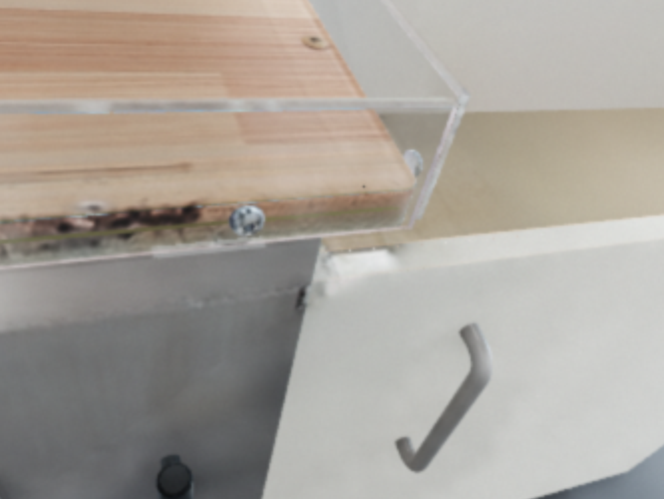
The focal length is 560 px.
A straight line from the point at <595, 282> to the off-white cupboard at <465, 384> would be 0.079 metres long.
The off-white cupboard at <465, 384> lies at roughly 0.265 metres from the camera.
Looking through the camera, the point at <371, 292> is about 0.219 metres away.
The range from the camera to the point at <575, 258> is 0.248 metres.
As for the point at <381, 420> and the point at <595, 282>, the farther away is the point at <381, 420>.
